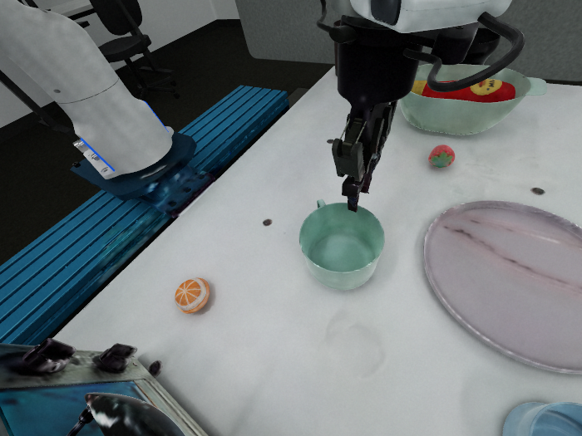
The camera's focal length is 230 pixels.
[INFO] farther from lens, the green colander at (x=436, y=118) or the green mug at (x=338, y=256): The green colander.
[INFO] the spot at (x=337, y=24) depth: 76 centimetres.
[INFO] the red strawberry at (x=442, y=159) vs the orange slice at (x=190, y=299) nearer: The orange slice.
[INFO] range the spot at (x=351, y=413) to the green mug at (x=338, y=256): 22 centimetres.
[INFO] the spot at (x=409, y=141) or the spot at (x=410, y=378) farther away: The spot at (x=409, y=141).
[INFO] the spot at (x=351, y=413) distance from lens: 28 centimetres.
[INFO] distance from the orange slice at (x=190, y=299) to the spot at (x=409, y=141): 60 centimetres.
